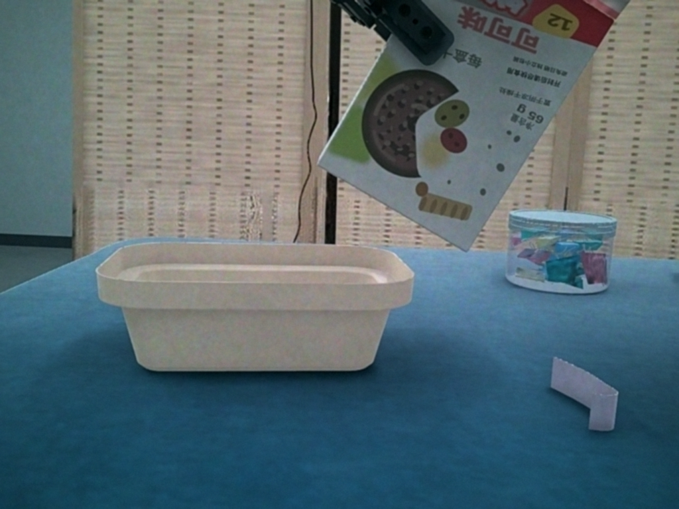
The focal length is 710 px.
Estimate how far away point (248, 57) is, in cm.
133.5
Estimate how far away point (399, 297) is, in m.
0.406
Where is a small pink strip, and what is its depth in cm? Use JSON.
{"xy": [593, 388], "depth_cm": 38.1}
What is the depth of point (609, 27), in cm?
38.4
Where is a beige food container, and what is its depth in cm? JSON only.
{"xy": [290, 317], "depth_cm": 40.8}
